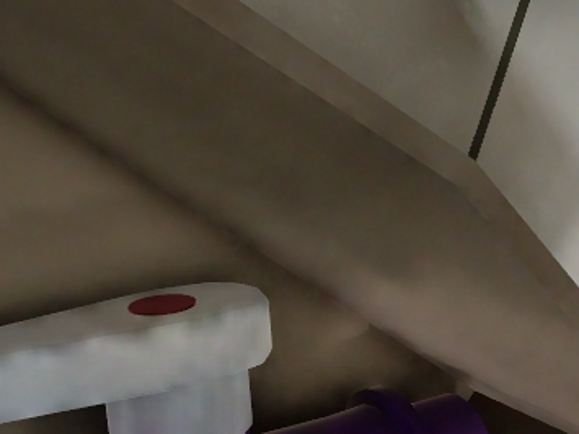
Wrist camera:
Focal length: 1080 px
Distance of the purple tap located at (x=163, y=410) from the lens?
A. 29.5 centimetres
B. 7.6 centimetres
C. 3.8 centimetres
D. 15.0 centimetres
D.
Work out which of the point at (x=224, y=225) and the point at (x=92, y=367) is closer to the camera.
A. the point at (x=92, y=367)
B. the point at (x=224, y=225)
A.
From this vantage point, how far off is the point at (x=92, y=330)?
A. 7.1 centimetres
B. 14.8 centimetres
B.
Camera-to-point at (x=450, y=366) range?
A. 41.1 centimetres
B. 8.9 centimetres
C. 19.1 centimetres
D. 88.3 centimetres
C.
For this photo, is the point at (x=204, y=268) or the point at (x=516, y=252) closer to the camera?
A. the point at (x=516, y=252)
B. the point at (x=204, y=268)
A.
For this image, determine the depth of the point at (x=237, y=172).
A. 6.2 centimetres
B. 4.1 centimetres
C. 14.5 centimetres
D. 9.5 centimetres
C.
